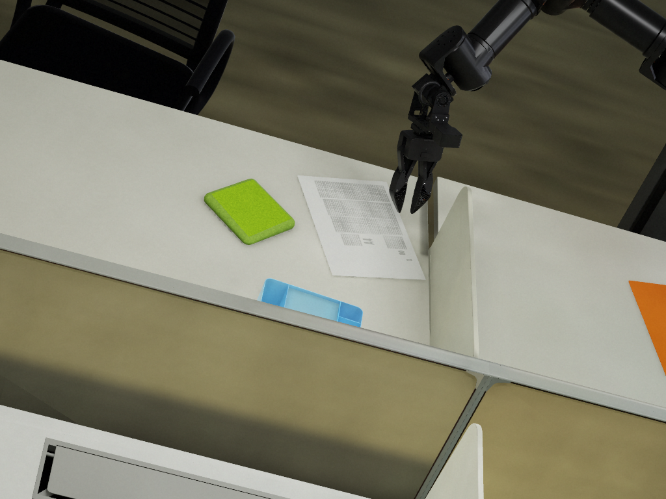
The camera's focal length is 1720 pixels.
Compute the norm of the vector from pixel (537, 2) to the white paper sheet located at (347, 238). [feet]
2.0 feet

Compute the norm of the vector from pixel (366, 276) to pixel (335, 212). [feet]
0.6 feet

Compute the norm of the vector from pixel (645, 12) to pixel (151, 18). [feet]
4.5 feet

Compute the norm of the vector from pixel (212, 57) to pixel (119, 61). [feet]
1.0 feet

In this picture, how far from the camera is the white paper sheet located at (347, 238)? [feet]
11.6 feet

